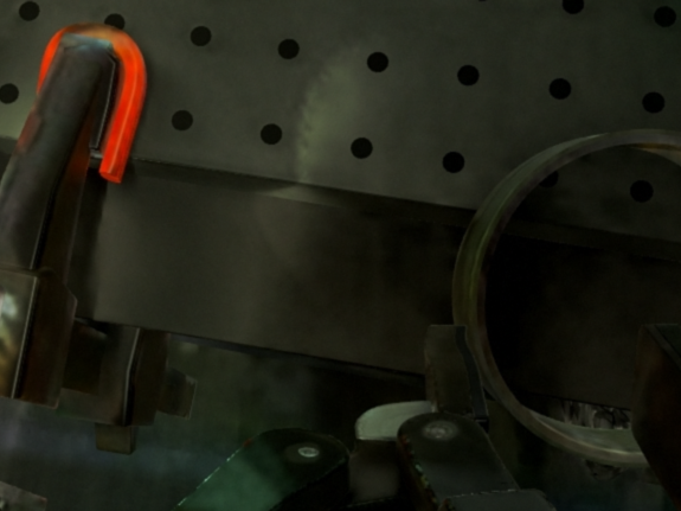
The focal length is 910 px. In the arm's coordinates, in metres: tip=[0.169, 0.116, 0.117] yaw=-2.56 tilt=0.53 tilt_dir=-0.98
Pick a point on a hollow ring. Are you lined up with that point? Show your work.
Hollow ring: pixel (588, 445)
Going straight down, the gripper lands at: (499, 389)
Offset right in the image ≈ 0.022 m
Offset up in the image ≈ -0.014 m
Image right, in the arm's axes = (cos(yaw), sin(yaw)) = (cos(-2.56), sin(-2.56)) = (-0.836, -0.549)
Image up, in the arm's axes = (-sin(yaw), cos(yaw)) = (0.549, -0.836)
Move = offset right · image right + offset up · image up = 0.022 · (-0.836, -0.549) + (-0.014) · (0.549, -0.836) = (-0.026, 0.000) m
New position = tip + move = (0.169, 0.116) + (-0.026, 0.000) = (0.143, 0.116) m
Distance to move = √((-0.026)² + 0.000²) = 0.026 m
Lined up (within 0.02 m)? 0.026 ≥ 0.02, so no
